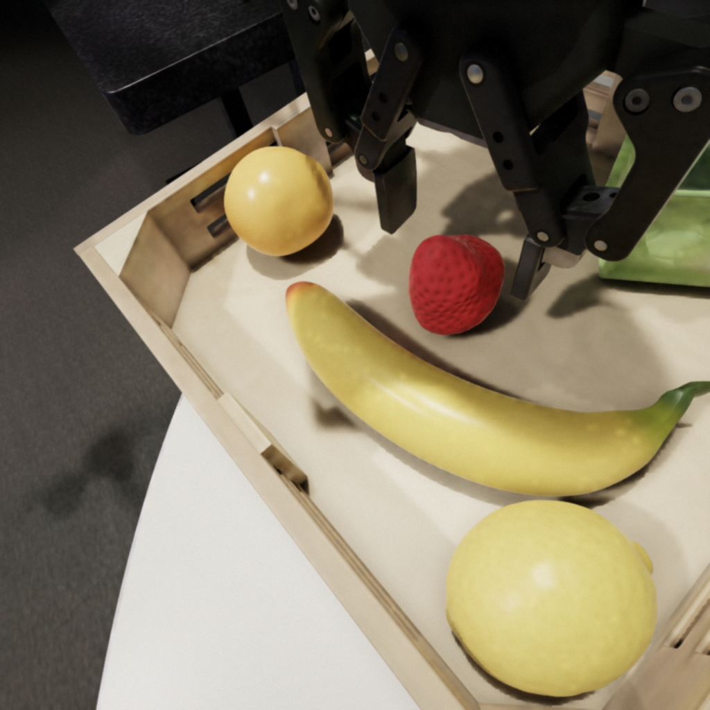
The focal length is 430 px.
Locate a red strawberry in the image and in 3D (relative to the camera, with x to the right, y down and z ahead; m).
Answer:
[440,298], at (0.038, -0.025, 0.192)

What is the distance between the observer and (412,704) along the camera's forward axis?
15.3cm

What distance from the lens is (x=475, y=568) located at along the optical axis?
0.418ft

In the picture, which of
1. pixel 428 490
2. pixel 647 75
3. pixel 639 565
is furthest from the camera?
pixel 428 490

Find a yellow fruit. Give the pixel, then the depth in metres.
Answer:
(286, 209), 0.225 metres

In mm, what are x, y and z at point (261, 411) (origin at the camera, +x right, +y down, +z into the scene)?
(-47, 28, 215)

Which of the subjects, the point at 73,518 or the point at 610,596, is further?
the point at 73,518

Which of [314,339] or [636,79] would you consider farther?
[314,339]

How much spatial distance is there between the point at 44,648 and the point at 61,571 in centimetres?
14.0

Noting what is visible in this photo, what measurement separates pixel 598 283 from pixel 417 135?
16.3 centimetres

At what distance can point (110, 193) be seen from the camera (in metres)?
1.605

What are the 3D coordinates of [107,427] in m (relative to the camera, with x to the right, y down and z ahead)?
(-0.634, 0.186, 1.107)

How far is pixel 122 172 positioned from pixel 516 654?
1971 millimetres

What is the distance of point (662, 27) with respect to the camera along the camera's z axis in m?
0.096

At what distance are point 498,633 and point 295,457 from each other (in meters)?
0.110

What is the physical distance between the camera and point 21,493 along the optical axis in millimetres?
1055

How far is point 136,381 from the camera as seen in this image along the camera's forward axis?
3.820ft

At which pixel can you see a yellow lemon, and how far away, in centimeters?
(536,610), 11.4 centimeters

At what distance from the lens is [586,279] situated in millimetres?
221

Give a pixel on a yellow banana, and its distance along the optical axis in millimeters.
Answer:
[603, 452], 150 millimeters

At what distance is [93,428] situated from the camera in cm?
111.2
